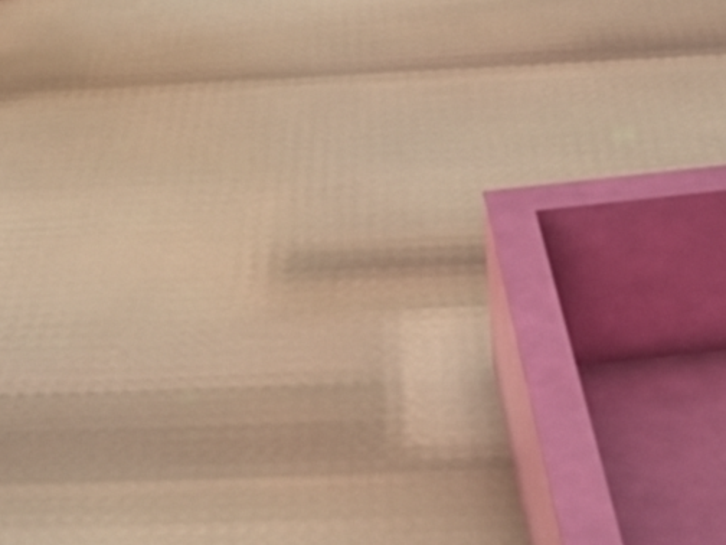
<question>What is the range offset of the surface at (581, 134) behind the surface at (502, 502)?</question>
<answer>about 9.3 cm</answer>
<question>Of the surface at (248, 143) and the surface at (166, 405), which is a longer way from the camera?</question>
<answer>the surface at (248, 143)</answer>
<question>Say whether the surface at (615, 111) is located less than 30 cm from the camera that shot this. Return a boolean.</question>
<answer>false</answer>
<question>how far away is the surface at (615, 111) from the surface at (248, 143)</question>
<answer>about 8.2 cm</answer>
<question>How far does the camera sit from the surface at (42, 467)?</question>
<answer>about 34.4 cm</answer>
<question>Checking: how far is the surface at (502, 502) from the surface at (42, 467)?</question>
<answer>about 8.4 cm</answer>
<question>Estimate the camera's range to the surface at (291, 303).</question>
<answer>about 37.8 cm</answer>
